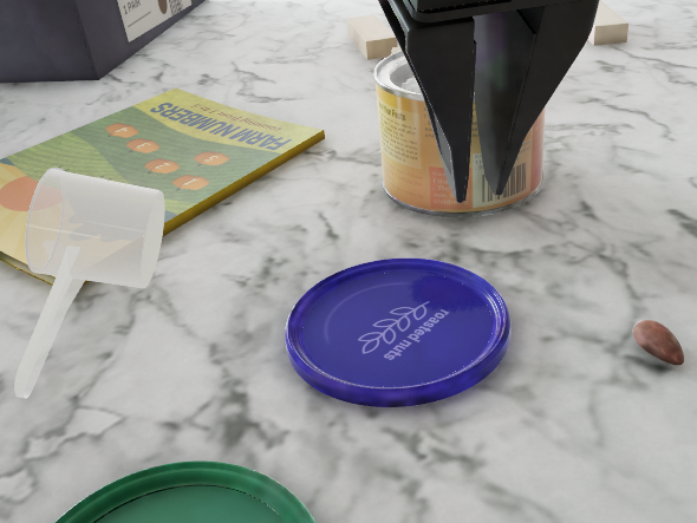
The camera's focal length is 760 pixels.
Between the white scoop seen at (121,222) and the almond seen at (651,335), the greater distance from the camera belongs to the white scoop.
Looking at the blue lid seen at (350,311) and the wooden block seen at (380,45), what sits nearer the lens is the blue lid.
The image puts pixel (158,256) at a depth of 37 centimetres.
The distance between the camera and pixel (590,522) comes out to 22 centimetres.
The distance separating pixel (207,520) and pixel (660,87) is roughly 41 centimetres.
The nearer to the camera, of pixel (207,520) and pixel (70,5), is pixel (207,520).
